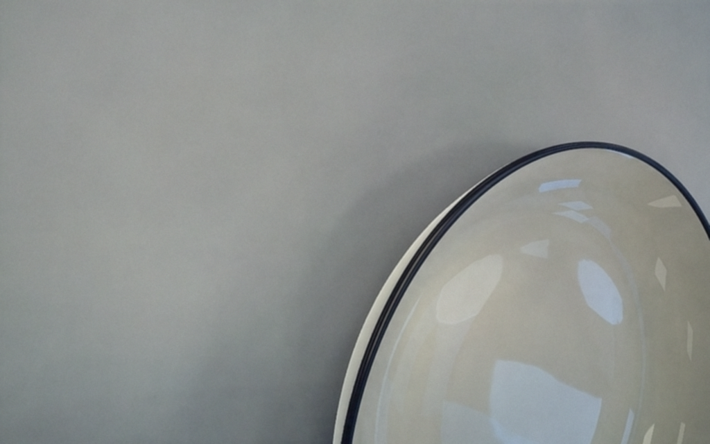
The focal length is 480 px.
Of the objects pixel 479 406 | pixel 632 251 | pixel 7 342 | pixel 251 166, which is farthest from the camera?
pixel 632 251

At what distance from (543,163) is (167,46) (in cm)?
11.1

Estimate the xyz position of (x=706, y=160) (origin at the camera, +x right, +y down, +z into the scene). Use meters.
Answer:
(0.178, -0.031, 0.240)

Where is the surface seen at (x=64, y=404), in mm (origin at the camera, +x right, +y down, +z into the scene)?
(-69, 43, 112)

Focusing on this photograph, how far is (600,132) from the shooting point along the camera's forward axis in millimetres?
201

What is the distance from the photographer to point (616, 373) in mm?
195

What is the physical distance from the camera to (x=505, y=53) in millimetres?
174

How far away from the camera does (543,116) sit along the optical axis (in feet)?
0.605

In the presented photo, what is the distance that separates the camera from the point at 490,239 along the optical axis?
0.525 ft

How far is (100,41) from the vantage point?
0.370ft

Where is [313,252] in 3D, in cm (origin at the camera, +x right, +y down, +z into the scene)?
(-1.2, 0.9, 14.1)

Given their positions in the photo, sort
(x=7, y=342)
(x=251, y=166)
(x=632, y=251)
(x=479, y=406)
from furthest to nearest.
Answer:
(x=632, y=251)
(x=479, y=406)
(x=251, y=166)
(x=7, y=342)

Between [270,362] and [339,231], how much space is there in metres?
0.043

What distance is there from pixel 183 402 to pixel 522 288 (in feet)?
0.378

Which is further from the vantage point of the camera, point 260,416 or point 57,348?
point 260,416

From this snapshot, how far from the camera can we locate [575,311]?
0.597ft

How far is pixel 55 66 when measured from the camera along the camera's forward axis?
0.109 meters

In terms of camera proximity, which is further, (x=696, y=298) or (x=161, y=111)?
(x=696, y=298)

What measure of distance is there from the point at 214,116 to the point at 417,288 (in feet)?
0.252

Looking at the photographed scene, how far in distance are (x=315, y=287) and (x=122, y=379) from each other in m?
0.055

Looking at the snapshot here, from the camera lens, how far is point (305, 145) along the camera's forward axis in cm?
13.8

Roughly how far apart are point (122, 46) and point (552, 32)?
0.154m
